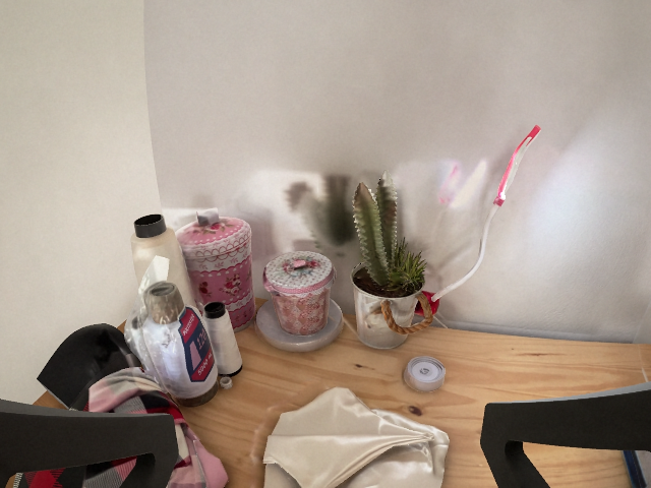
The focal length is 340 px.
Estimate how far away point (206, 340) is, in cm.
41.4
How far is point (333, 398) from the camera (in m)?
0.412
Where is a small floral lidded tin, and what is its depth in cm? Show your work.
Pixel: (293, 314)
Endpoints: (276, 316), (328, 310)
Span in the image = sqrt((328 - 276)^2 + (316 - 310)^2) = 52 px
Physical span: about 8.4 cm
Depth = focal length * physical span / span in the image = 340 * 8.4 / 52 = 54.9 cm
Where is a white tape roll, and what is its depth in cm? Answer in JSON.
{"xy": [420, 368], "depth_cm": 46.3}
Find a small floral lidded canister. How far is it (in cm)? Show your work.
Pixel: (299, 270)
Endpoints: (262, 275), (336, 275)
Span in the image = 336 - 262 = 74 px
Physical span: about 11.6 cm
Depth = focal length * physical span / span in the image = 340 * 11.6 / 74 = 53.3 cm
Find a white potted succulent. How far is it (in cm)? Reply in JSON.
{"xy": [383, 307], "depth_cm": 45.8}
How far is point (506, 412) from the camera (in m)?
0.069
